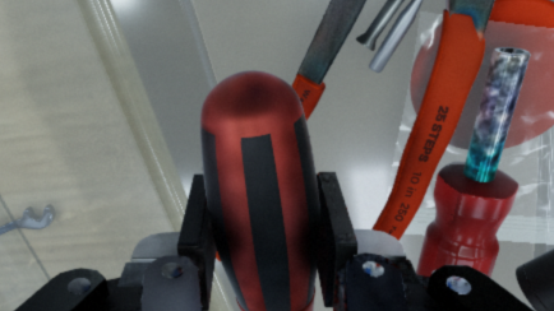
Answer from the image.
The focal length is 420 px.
In terms of depth, which comes first from the camera: the red disc at <526, 8> or the point at <378, 256>? point at <378, 256>
For my depth test, please say which of the point at <517, 274> and the point at <346, 218> is the farther object. point at <517, 274>
How far into the scene is the point at <310, 191>, counting from the camera? Use millimetres. Number only. 110
Check whether the distance from the camera to the point at <230, 261> is below 200 millimetres. Yes or no? yes
Please report the distance between the lens and the point at <202, 222>. Use millimetres. Number only. 108
Could you estimate how far the point at <363, 259> is from the camera? Use millimetres. Number only. 98
I want to know how far the point at <346, 218> is from the red disc at <526, 8>. Use millimetres. Number only. 98
Give me the direct distance from the point at <363, 259> to the point at <378, 256>. Use millimetres. Number only. 4
